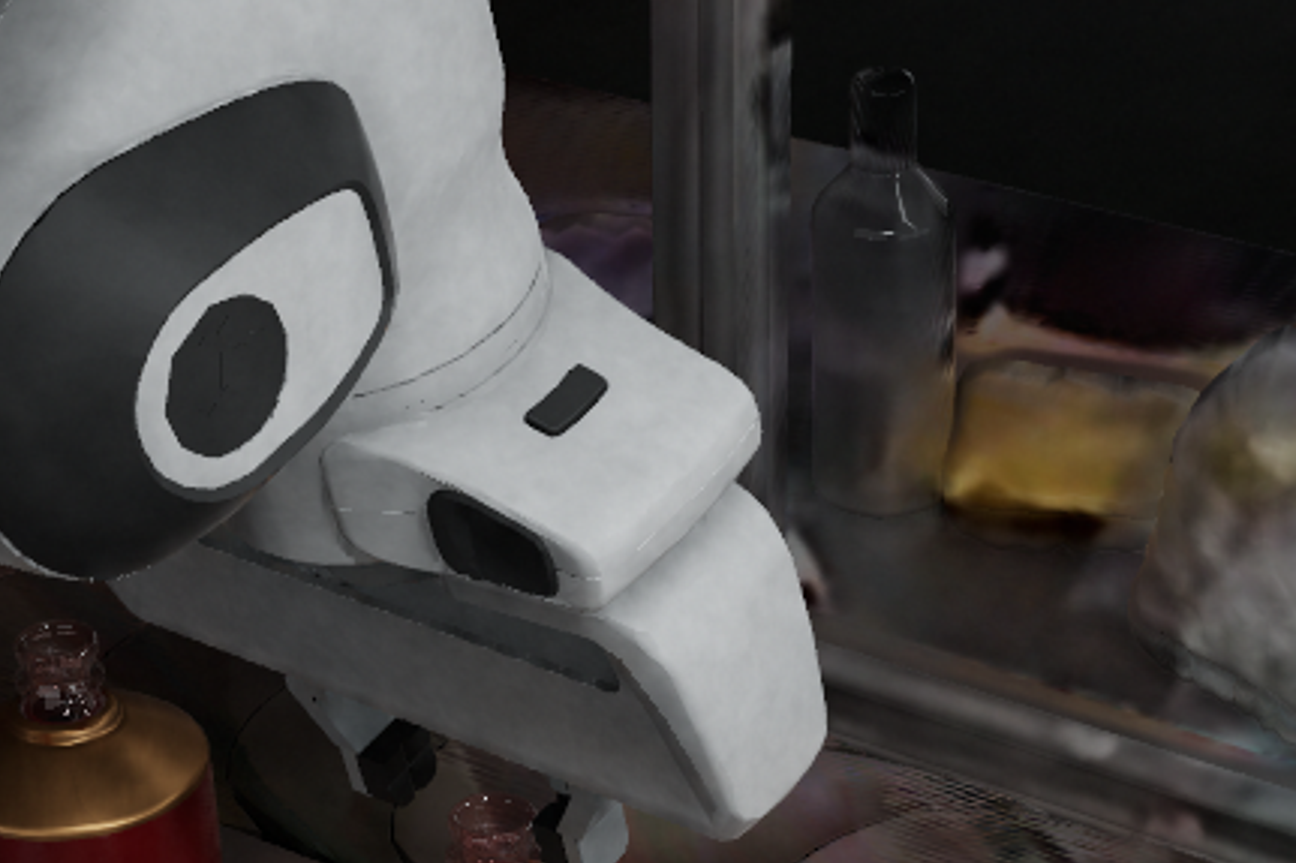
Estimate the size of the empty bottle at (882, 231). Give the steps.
Physical size ≈ 19.2 cm
Opposite edges: (882, 66), (882, 516)
Size in the image = 516 - 66 = 450 px
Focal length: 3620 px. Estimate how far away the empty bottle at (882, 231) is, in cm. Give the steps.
Depth = focal length · physical size / size in the image = 3620 · 19.2 / 450 = 154.5 cm
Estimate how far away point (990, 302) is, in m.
1.704
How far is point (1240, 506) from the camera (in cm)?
130.3
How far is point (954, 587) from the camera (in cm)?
148.5
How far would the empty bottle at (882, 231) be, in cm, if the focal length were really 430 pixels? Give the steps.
Depth = focal length · physical size / size in the image = 430 · 19.2 / 450 = 18.3 cm
